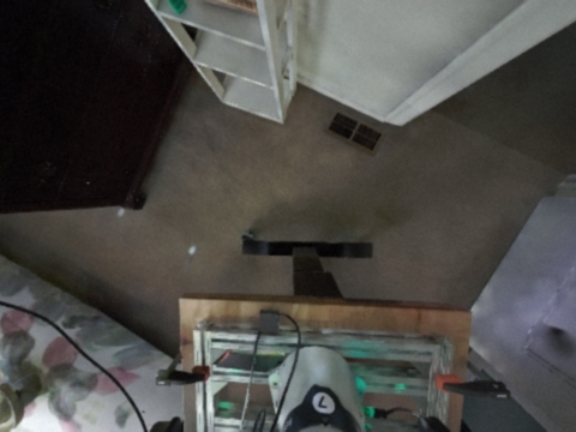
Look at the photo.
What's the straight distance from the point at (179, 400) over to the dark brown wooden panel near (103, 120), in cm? about 127.5cm
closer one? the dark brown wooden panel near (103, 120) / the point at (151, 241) the dark brown wooden panel near (103, 120)
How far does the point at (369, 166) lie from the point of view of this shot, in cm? about 118.8cm
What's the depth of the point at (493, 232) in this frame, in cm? about 120.0cm
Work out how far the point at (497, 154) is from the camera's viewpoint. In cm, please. about 116.1cm
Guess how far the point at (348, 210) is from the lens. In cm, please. about 121.6cm
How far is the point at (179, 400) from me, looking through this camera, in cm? about 107.7cm
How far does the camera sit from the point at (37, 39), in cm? about 54.4cm
